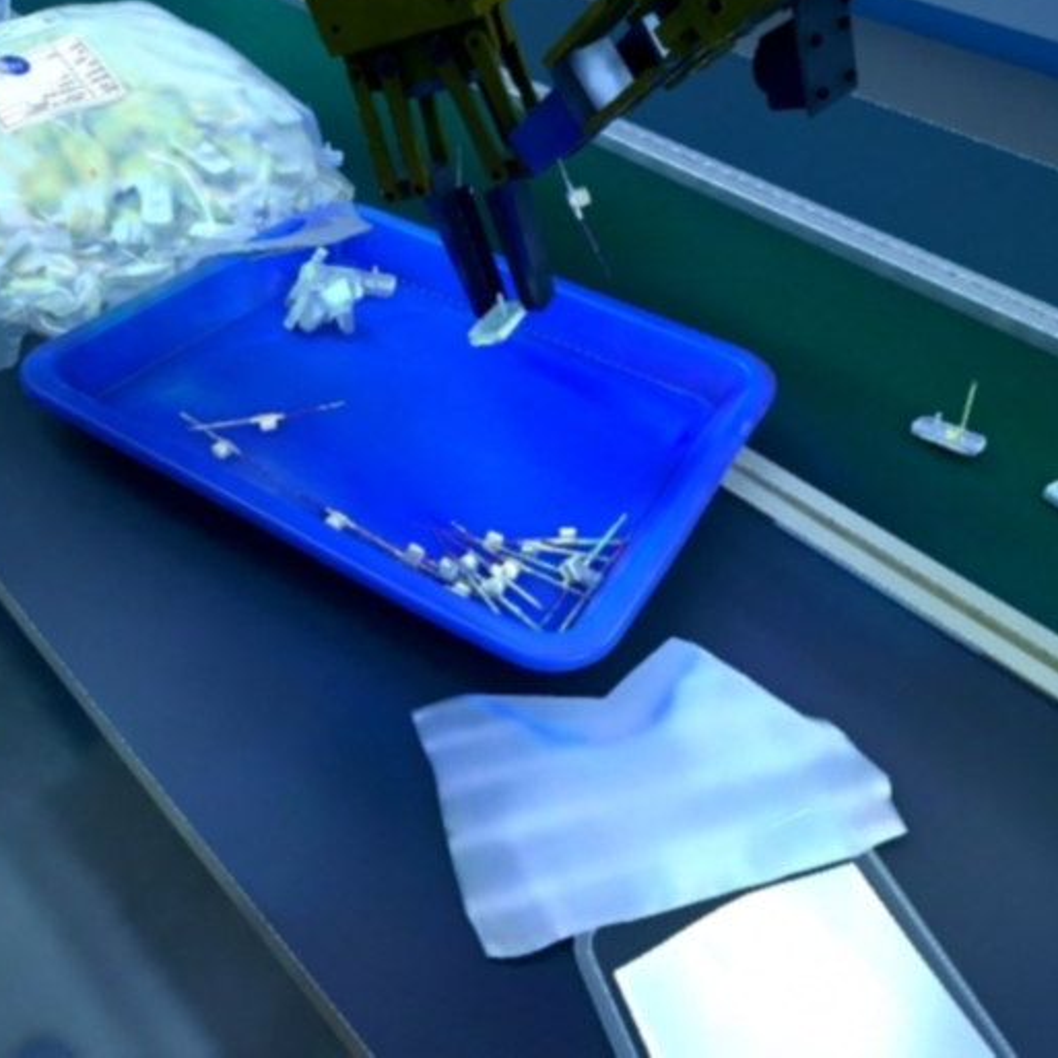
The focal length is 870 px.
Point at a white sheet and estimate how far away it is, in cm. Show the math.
Pixel: (700, 770)
Opposite edges: (447, 837), (832, 723)
Size in pixels = sqrt((832 - 447)^2 + (837 - 723)^2) = 402 px
Actual size ≈ 16.9 cm
Depth = focal length * actual size / size in pixels = 870 * 16.9 / 402 = 36.6 cm
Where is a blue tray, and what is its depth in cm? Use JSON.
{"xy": [493, 430], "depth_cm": 49.2}
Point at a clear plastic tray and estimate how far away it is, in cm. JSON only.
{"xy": [621, 1026], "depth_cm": 27.9}
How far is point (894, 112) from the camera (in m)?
0.982
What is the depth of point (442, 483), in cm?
45.6
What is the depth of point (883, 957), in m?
0.303
